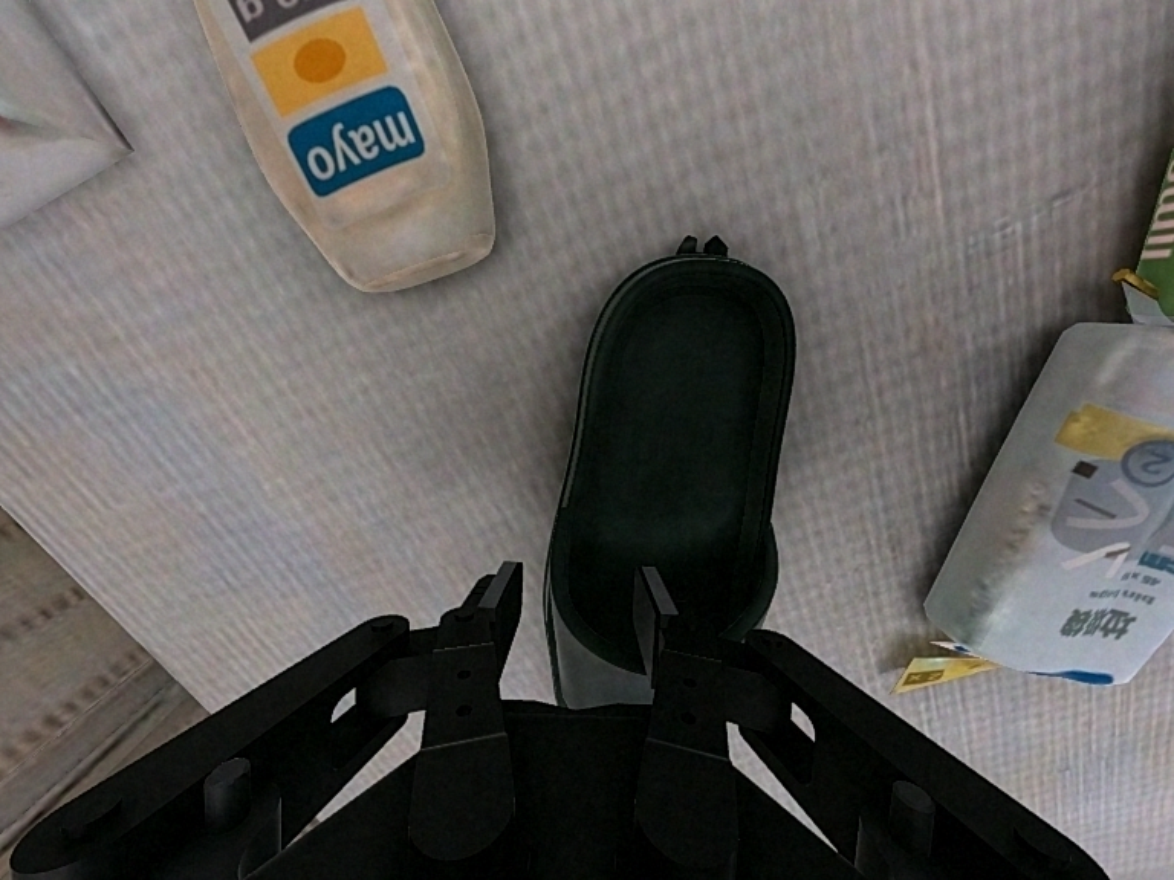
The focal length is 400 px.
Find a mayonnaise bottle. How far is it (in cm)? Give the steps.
Location: (338, 161)
Opposite edges: (258, 162), (467, 79)
Size in pixels = √((467 - 258)² + (162 - 79)²) = 225 px
Actual size ≈ 7.3 cm
Depth = focal length × actual size / size in pixels = 400 × 7.3 / 225 = 13.0 cm
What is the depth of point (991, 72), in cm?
15.7
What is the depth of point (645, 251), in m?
0.175
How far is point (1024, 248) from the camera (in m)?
0.178
